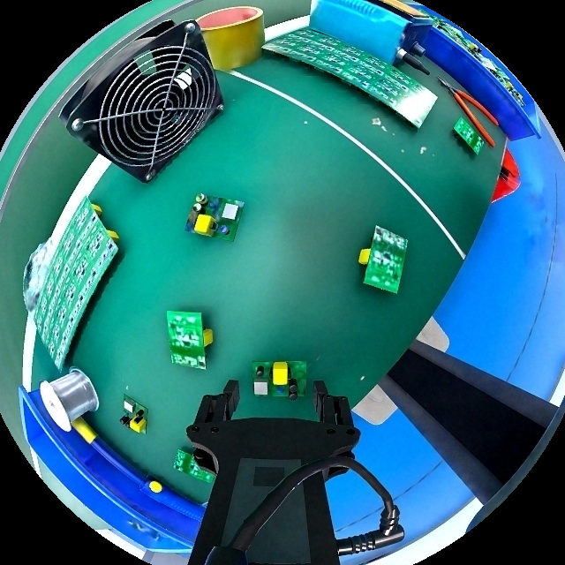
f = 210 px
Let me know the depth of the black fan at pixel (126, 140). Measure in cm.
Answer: The distance from the camera to the black fan at pixel (126, 140) is 12.2 centimeters.
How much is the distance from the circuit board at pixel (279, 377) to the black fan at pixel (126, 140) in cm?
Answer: distance from the circuit board at pixel (279, 377) to the black fan at pixel (126, 140) is roughly 24.2 centimeters
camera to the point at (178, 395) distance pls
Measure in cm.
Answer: From the lens, the point at (178, 395) is about 18.0 centimeters away.
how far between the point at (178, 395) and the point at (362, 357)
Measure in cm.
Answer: distance from the point at (178, 395) to the point at (362, 357) is roughly 18.5 centimeters
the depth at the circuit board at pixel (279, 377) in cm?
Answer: The circuit board at pixel (279, 377) has a depth from the camera of 16.1 centimeters.
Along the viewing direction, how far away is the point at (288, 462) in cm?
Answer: Looking through the camera, the point at (288, 462) is about 6.9 centimeters away.
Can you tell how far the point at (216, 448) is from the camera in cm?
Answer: In this image, the depth of the point at (216, 448) is roughly 7.5 centimeters.
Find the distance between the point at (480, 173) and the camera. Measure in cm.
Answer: The z-distance from the camera to the point at (480, 173) is 17.4 centimeters.
